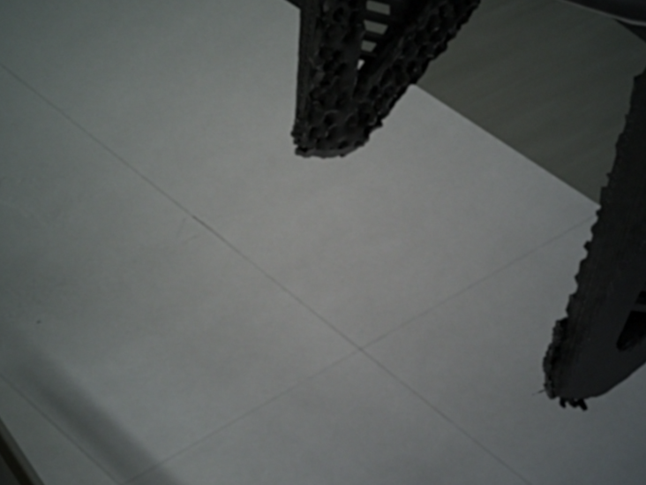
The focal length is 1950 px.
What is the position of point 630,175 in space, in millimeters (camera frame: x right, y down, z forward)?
(56, -12, 354)

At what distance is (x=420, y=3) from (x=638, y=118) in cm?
11.5

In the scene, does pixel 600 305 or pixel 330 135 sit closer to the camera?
pixel 600 305

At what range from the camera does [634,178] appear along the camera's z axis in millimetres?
353

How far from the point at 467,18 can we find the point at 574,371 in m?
0.108

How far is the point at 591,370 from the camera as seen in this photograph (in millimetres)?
386

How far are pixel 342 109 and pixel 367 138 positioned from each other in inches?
0.49

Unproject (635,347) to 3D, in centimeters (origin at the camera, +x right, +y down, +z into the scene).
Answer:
(6.2, 2.1, 38.8)

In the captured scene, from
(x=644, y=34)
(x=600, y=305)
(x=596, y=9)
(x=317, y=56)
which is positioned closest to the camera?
(x=596, y=9)

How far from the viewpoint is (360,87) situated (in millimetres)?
450

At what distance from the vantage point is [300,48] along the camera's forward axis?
1.444 feet

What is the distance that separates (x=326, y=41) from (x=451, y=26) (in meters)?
0.035

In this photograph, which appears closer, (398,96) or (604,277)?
(604,277)

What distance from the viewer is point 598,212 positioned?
364 mm

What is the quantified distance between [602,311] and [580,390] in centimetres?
2.4

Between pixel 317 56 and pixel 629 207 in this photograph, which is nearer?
pixel 629 207

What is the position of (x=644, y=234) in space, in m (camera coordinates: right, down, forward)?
(0.058, -0.001, 0.355)

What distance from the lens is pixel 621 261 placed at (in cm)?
36.2

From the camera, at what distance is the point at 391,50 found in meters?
0.450

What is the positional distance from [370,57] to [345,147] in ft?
0.072

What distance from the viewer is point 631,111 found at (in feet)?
1.149

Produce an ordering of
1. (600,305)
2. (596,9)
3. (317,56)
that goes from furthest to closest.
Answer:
(317,56) → (600,305) → (596,9)

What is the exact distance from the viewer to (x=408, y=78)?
0.456m
